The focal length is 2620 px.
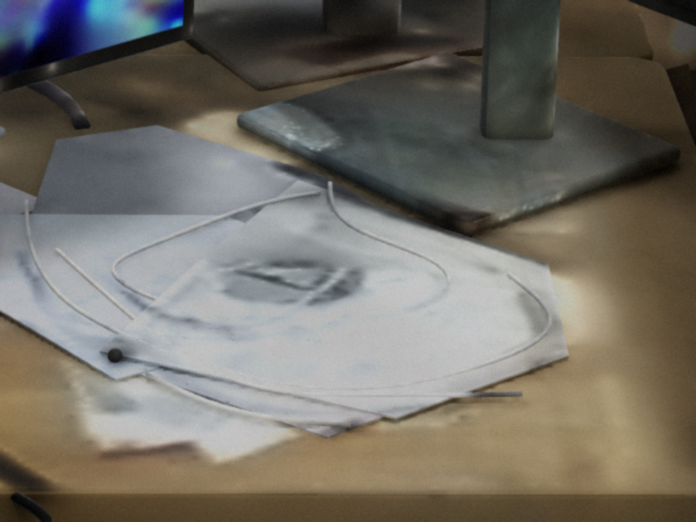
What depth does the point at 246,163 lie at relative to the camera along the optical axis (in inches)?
70.97

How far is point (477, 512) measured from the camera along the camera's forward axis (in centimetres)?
141.6

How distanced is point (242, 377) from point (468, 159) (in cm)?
34.1

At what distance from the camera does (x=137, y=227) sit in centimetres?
169.9

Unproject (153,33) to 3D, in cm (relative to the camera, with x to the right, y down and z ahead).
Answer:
(-11.6, -13.5, 155.6)

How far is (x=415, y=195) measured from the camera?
1.73m

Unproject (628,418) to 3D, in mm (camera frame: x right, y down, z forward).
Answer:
(160, 89, 1489)

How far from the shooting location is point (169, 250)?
1666mm

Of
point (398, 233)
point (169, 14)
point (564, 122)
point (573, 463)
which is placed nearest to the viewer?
point (573, 463)

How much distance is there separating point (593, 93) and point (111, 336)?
0.53m

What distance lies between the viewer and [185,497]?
140.7 centimetres

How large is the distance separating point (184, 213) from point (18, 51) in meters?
0.27

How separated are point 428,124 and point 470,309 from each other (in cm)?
27.9

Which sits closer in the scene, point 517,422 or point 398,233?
point 517,422

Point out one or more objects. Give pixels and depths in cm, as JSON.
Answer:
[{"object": "paper sheet", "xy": [321, 304], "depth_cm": 159.4}]

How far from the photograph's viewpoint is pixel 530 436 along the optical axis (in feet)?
4.82

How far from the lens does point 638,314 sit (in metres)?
1.61

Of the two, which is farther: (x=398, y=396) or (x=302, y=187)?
(x=302, y=187)
